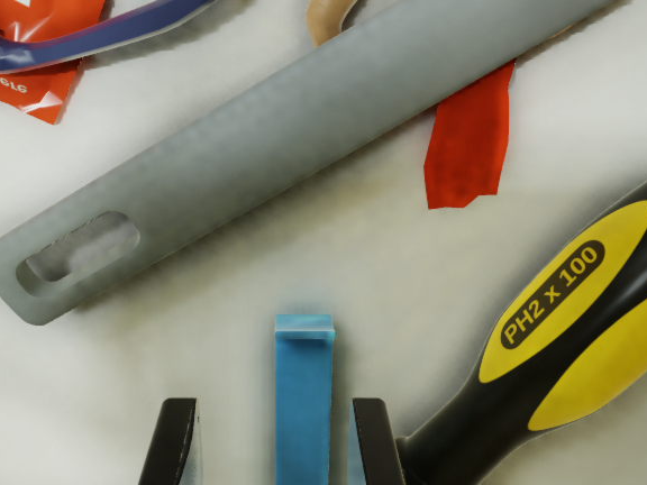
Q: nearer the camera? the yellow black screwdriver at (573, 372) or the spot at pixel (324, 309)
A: yellow black screwdriver at (573, 372)
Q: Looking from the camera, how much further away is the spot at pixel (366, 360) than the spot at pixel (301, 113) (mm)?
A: 39
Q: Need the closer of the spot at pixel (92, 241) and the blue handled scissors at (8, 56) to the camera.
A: blue handled scissors at (8, 56)
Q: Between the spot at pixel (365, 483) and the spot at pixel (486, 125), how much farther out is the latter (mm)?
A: 33
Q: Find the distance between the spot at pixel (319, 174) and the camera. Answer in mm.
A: 158
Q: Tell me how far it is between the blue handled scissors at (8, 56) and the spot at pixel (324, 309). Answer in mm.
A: 86
